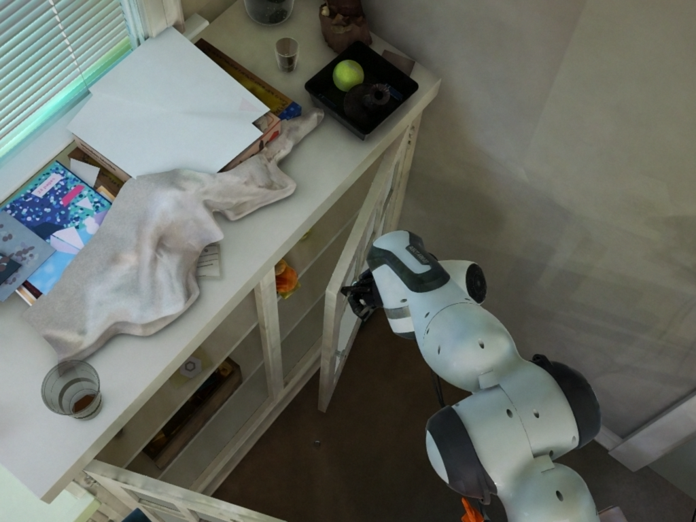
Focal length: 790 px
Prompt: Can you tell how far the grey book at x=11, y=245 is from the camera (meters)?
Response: 1.37

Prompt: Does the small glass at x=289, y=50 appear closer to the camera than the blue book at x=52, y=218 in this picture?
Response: No

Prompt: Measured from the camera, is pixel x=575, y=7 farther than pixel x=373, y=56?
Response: No

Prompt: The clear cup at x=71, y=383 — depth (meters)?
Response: 1.30

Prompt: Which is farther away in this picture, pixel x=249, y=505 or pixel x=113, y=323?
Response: pixel x=249, y=505

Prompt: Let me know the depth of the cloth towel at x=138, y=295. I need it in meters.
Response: 1.34

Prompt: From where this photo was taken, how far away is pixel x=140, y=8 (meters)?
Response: 1.45

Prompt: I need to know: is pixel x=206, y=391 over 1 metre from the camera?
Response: Yes

